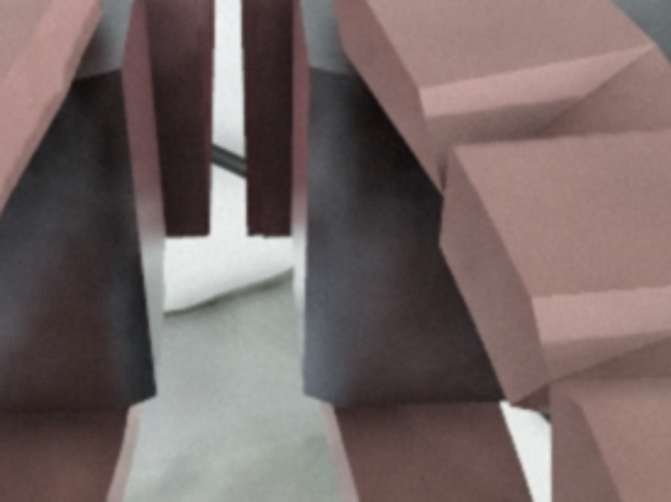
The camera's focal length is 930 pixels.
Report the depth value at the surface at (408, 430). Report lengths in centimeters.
roughly 5.5 cm
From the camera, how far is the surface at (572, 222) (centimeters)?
roughly 2.6 cm
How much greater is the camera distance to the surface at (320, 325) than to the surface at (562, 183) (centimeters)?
roughly 2.4 cm
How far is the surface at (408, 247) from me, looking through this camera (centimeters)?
roughly 4.8 cm
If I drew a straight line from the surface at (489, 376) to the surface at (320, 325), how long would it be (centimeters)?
roughly 1.0 cm
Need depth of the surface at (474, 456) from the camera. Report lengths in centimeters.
roughly 5.4 cm
